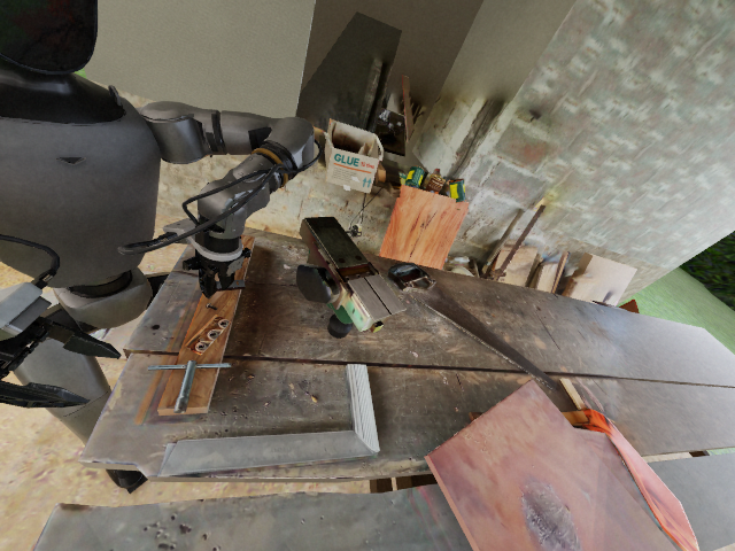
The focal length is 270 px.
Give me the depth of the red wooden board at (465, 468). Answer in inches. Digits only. 16.7
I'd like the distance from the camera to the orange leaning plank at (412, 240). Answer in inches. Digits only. 69.3
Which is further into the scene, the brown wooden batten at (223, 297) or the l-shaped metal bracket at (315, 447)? brown wooden batten
